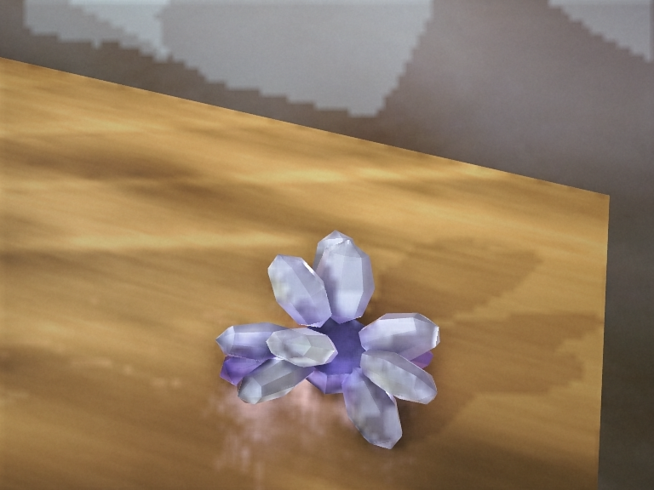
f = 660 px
Input: the camera and the purple ornament at (371, 353) more than 0.1 m apart?
Output: yes
Input: In this picture, how far from the camera is the surface at (295, 346) in meters?
Output: Looks like 0.22 m.
Input: I want to know how far the surface at (357, 361) is from the camera. Answer in meters.
Output: I'd estimate 0.24 m.
